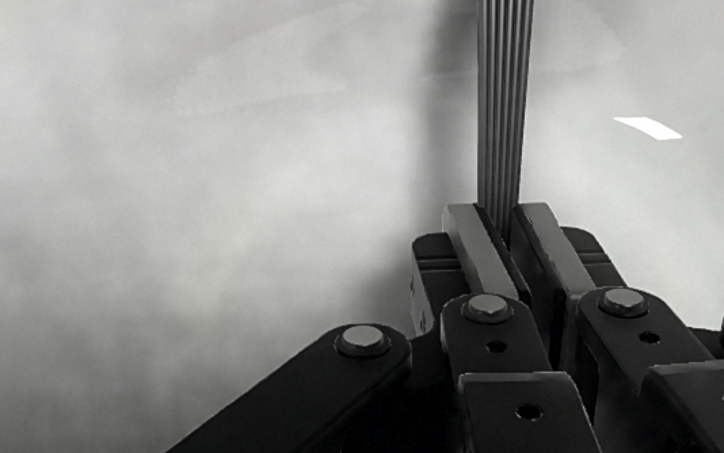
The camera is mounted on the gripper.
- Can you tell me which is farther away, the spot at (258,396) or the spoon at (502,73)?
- the spoon at (502,73)
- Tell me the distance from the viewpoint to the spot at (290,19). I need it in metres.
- approx. 0.163 m
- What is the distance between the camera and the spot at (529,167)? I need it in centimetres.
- approx. 19.2 cm
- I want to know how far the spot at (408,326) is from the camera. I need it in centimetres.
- approx. 19.5 cm
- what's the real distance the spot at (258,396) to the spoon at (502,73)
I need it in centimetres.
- approx. 7.3 cm
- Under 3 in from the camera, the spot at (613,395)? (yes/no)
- no
